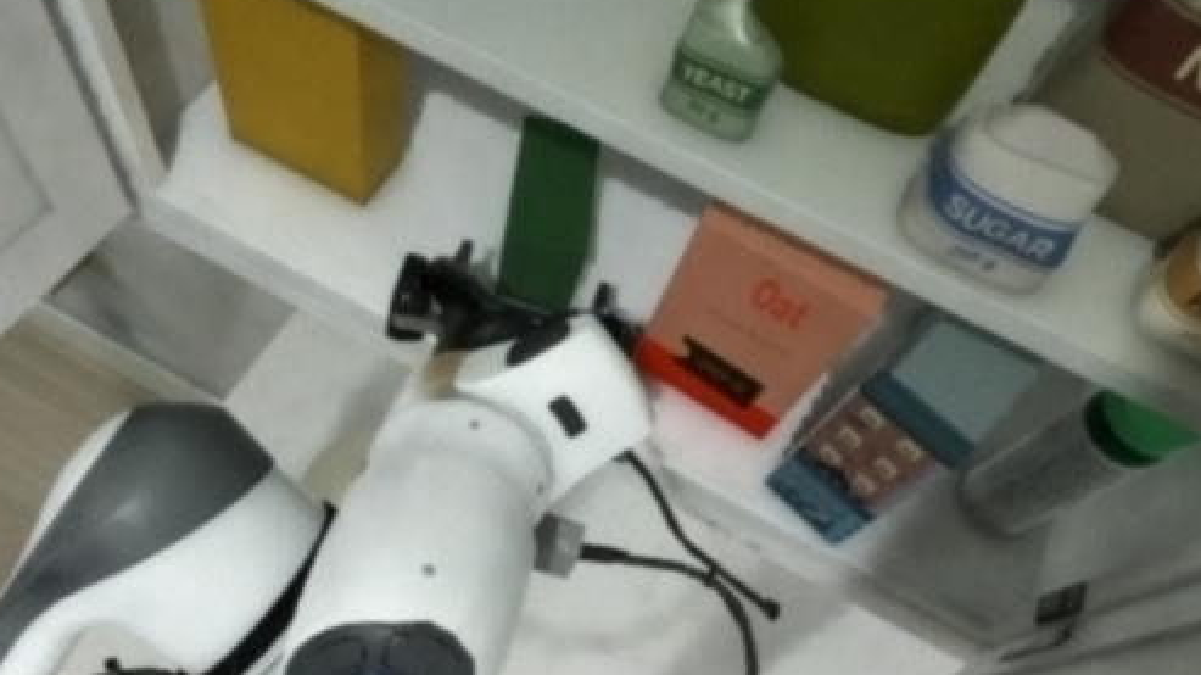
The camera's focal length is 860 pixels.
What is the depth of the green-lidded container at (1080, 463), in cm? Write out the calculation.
True size ≈ 5.5 cm
Edge pixels: (1057, 416), (1096, 494)
Apparent size = √((1096 - 1057)² + (494 - 416)²) = 87 px
Depth = focal length × true size / apparent size = 860 × 5.5 / 87 = 54.4 cm
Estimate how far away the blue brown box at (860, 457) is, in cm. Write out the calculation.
True size ≈ 7.1 cm
Edge pixels: (822, 419), (904, 501)
Apparent size = √((904 - 822)² + (501 - 419)²) = 116 px
Depth = focal length × true size / apparent size = 860 × 7.1 / 116 = 52.6 cm
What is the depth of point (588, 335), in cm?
37.8
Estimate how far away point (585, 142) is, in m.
0.654
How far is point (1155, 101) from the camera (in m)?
0.394
